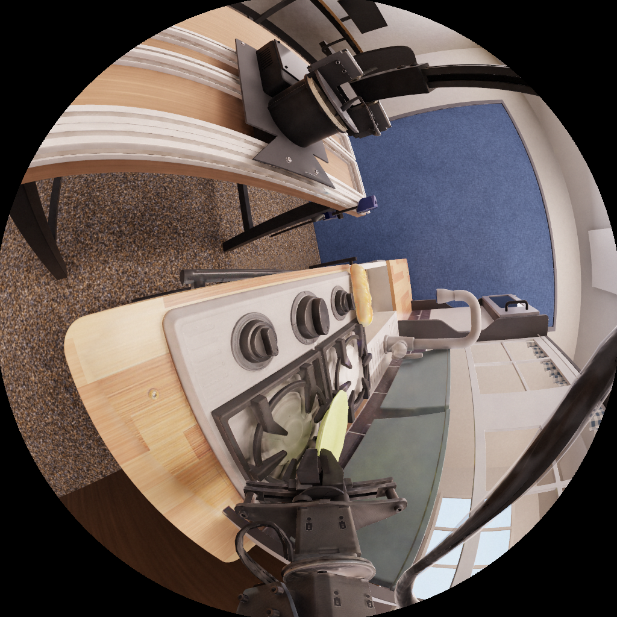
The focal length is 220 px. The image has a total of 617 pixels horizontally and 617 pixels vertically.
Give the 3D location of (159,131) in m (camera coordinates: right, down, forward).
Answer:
(-0.108, -0.129, 0.093)

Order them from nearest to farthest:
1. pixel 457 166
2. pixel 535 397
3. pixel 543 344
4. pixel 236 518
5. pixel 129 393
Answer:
pixel 129 393, pixel 236 518, pixel 535 397, pixel 543 344, pixel 457 166

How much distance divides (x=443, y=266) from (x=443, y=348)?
62.1cm

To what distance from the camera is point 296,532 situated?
6.2 cm

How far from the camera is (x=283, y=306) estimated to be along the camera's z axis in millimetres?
207

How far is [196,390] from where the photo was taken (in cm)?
12.7

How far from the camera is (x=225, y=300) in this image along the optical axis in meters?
0.158

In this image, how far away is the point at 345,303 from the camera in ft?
0.935

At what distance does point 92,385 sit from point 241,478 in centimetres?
14.1

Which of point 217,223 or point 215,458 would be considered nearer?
point 215,458

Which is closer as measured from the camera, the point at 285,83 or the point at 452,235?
the point at 285,83

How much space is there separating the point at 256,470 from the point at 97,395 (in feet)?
0.435

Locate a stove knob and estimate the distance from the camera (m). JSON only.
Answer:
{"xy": [262, 336], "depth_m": 0.161}

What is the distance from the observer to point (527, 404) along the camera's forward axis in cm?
21.2

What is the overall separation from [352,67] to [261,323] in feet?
0.862

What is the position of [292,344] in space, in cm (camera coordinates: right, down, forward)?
(-1.6, 3.6, 21.4)

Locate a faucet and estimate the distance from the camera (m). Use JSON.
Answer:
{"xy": [442, 293], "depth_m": 0.434}

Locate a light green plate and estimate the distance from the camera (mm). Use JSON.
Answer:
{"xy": [335, 417], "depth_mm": 199}

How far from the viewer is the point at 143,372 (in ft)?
0.351

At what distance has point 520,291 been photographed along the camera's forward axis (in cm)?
66.2

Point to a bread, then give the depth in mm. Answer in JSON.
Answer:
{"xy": [358, 272], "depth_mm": 329}
